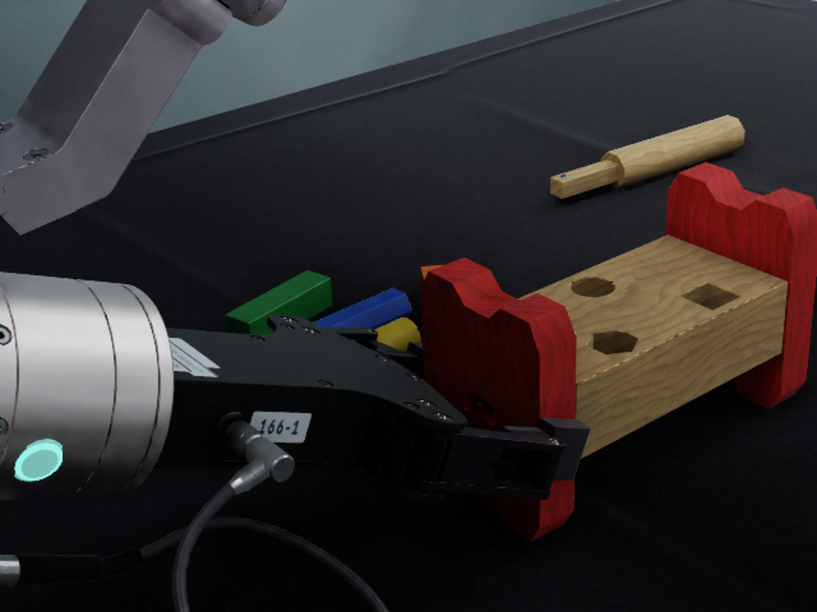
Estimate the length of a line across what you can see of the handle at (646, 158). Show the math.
Real size ~ 2.0 cm
Edges: (641, 141), (652, 177)
Size in the image = sqrt((652 - 641)**2 + (177 - 141)**2) = 38 px
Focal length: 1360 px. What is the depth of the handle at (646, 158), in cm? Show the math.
Distance from the camera = focal length * real size / size in the image = 1360 * 2.0 / 38 = 71.6 cm
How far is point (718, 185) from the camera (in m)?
0.514
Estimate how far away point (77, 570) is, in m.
0.374
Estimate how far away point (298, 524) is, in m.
0.473
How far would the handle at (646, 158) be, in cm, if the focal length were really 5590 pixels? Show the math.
Distance from the camera = focal length * real size / size in the image = 5590 * 2.0 / 38 = 294.2 cm
